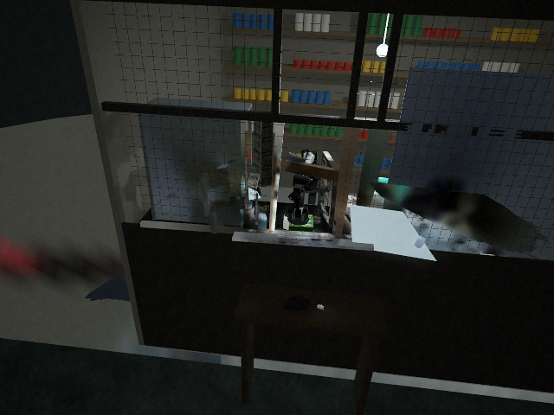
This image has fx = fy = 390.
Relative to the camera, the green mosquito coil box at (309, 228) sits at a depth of 215 centimetres.
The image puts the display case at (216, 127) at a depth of 191 centimetres.
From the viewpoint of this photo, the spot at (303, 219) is 221 centimetres away.
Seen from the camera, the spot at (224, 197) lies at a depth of 210 centimetres.
